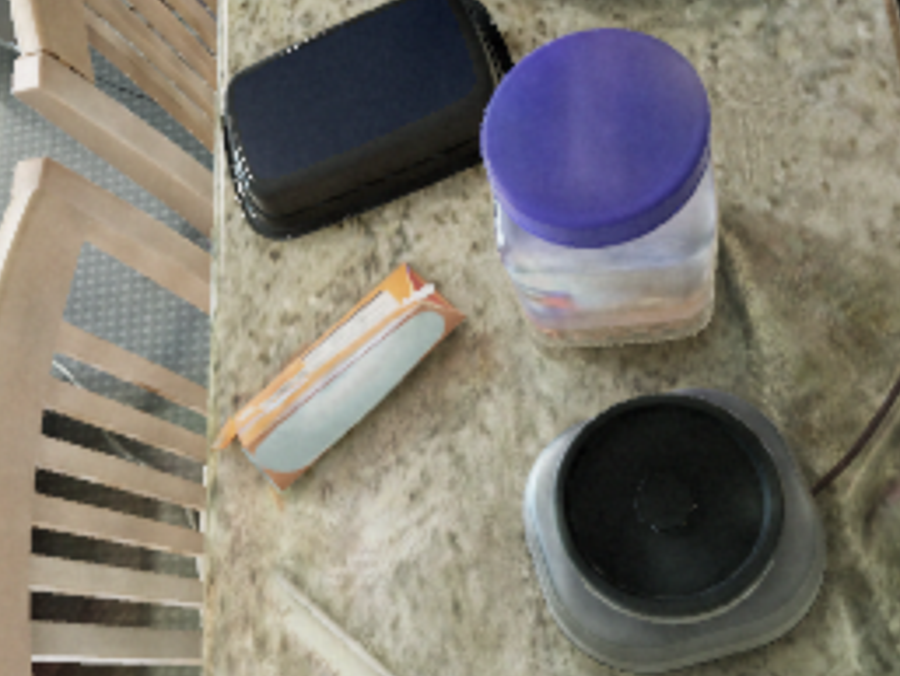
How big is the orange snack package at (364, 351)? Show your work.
Actual size ≈ 16.4 cm
Edge pixels: (252, 458), (433, 287)
Apparent size = √((433 − 252)² + (458 − 287)²) = 249 px
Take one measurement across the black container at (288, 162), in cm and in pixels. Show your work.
Actual size ≈ 23.1 cm
Edge pixels: (227, 171), (507, 51)
Apparent size = √((507 − 227)² + (171 − 51)²) = 305 px
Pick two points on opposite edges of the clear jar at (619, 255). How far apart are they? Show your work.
Actual size ≈ 11.2 cm
Edge pixels: (508, 282), (717, 232)
Apparent size = √((717 − 508)² + (282 − 232)²) = 215 px
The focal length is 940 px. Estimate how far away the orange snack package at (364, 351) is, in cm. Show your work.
Distance = focal length × actual size ÷ apparent size = 940 × 16.4 ÷ 249 = 61.9 cm
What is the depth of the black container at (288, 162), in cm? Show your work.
Distance = focal length × actual size ÷ apparent size = 940 × 23.1 ÷ 305 = 71.2 cm
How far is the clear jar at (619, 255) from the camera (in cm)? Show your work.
Distance = focal length × actual size ÷ apparent size = 940 × 11.2 ÷ 215 = 49.0 cm
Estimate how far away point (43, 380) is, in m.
0.713
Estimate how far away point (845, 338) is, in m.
0.576
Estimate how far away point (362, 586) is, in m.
0.618
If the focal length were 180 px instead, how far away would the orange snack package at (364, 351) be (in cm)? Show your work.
Distance = focal length × actual size ÷ apparent size = 180 × 16.4 ÷ 249 = 11.9 cm
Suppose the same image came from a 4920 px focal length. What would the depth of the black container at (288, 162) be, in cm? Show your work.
Distance = focal length × actual size ÷ apparent size = 4920 × 23.1 ÷ 305 = 372.6 cm
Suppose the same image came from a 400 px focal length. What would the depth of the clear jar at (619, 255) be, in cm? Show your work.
Distance = focal length × actual size ÷ apparent size = 400 × 11.2 ÷ 215 = 20.8 cm
